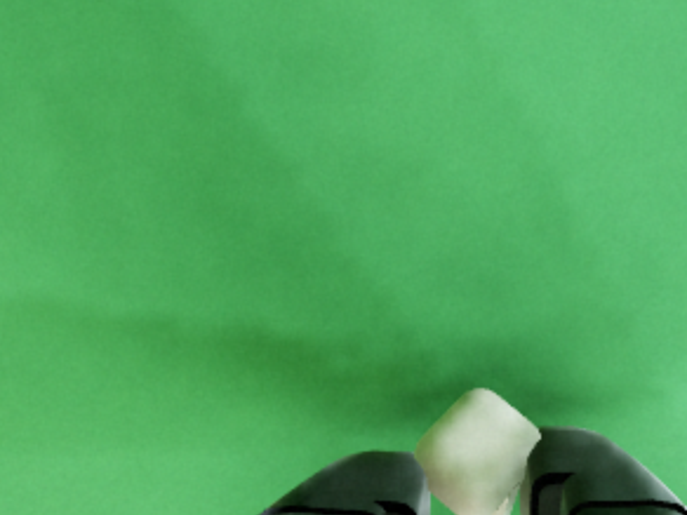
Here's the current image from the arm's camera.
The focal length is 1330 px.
<question>depth of point (64, 85)
I need it in cm. Round it. Just the number.</question>
<answer>8</answer>
<question>Depth to point (142, 76), please. I need it in cm. Round it. Just the number.</question>
<answer>8</answer>
<question>how far away is point (516, 67) from the camera in this shot
I need it in cm. Round it. Just the number.</question>
<answer>8</answer>
<question>How far does the camera sit from point (52, 10)? I need it in cm. Round it. Just the number.</question>
<answer>7</answer>
<question>Guess how far point (516, 38) is from the lens. I need it in cm. Round it. Just the number.</question>
<answer>8</answer>
<question>From the camera, how far is point (290, 299)? I need it in cm. Round it. Just the number.</question>
<answer>9</answer>
